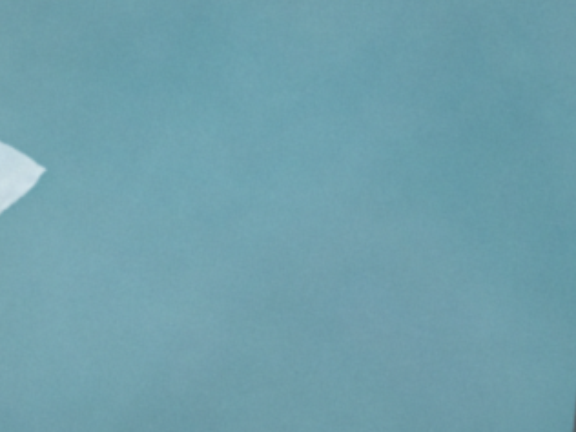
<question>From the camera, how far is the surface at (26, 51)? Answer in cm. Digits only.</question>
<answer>19.8</answer>
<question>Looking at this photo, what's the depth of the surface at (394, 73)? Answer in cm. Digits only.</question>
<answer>21.4</answer>
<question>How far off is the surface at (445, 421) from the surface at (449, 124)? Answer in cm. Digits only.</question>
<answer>5.1</answer>
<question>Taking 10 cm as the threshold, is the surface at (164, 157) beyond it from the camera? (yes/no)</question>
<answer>yes</answer>
